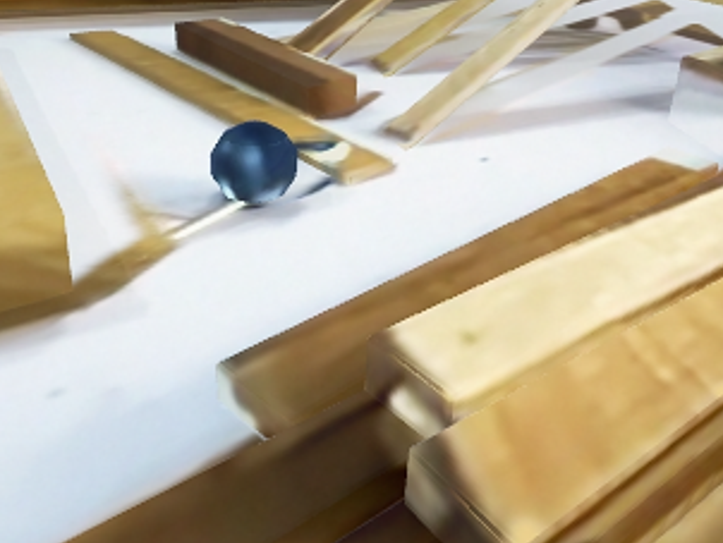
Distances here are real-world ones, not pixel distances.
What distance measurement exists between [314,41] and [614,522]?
0.997 ft

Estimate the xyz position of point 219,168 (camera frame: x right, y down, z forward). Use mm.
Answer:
(-38, -30, 215)

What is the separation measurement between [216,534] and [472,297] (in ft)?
0.19

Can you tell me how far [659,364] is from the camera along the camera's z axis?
125 millimetres

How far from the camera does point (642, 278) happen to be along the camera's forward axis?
14.9cm

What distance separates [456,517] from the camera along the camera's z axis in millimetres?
103

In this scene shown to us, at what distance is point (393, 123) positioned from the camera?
0.29 meters

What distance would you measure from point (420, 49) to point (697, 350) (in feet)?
0.88

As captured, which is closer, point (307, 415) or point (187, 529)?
point (187, 529)

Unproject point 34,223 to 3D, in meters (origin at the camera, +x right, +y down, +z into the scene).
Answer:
(-0.066, -0.011, 0.171)

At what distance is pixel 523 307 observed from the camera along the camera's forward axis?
5.46 inches

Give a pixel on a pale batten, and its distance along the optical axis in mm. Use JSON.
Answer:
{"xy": [604, 276], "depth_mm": 149}

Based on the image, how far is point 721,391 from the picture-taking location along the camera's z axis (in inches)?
4.66

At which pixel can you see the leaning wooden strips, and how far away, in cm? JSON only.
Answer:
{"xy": [513, 37], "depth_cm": 29.1}

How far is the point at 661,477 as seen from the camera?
0.371 feet

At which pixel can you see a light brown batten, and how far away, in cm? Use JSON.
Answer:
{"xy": [606, 405], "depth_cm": 11.6}

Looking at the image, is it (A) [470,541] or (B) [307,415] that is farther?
(B) [307,415]

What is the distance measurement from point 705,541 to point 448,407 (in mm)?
44

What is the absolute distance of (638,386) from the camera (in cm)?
12.0
